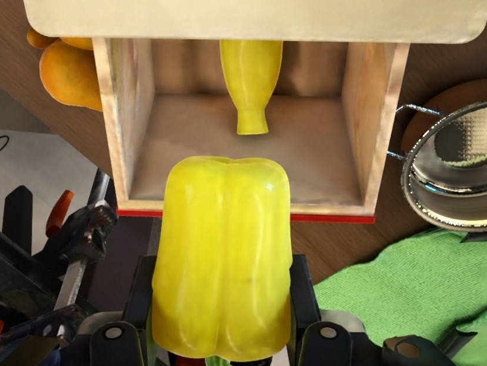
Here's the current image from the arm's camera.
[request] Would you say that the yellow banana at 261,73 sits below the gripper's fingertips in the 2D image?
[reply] No.
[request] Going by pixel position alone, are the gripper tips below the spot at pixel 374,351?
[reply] No.
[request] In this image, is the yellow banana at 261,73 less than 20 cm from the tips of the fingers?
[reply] Yes.
